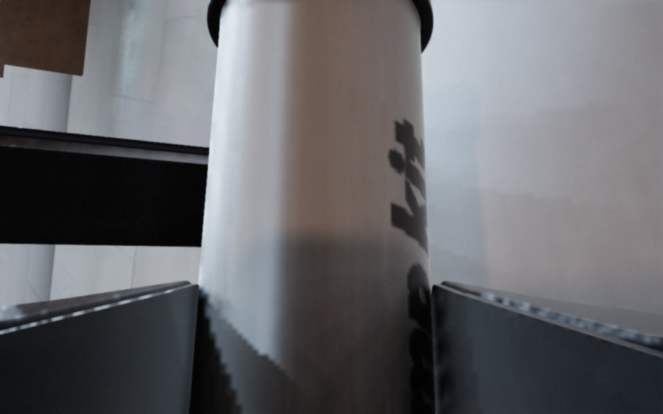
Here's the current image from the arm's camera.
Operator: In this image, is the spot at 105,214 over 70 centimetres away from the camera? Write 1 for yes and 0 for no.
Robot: 0
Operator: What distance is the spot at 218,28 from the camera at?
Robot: 12.1 centimetres
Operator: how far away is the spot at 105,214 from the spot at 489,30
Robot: 25.9 centimetres
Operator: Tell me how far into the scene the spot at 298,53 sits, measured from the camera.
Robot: 10.0 centimetres
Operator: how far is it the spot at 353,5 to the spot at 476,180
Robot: 9.8 centimetres
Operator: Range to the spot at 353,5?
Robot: 10.3 centimetres
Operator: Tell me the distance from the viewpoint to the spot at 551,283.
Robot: 16.9 centimetres
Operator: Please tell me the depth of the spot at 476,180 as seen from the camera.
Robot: 19.1 centimetres
